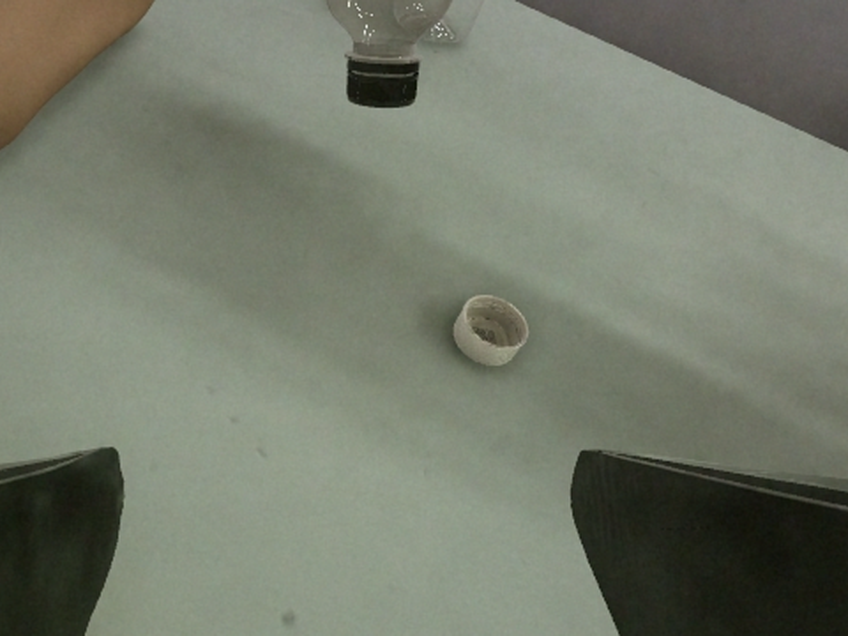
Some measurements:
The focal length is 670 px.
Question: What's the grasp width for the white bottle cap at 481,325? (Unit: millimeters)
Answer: roughly 29 mm

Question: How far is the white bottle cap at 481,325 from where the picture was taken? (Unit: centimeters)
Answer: The depth is 30.7 cm.

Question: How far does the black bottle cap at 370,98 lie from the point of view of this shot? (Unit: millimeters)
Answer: I'd say 277 mm.

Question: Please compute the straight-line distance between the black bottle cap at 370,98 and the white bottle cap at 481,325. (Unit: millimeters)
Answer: Around 112 mm, point to point.

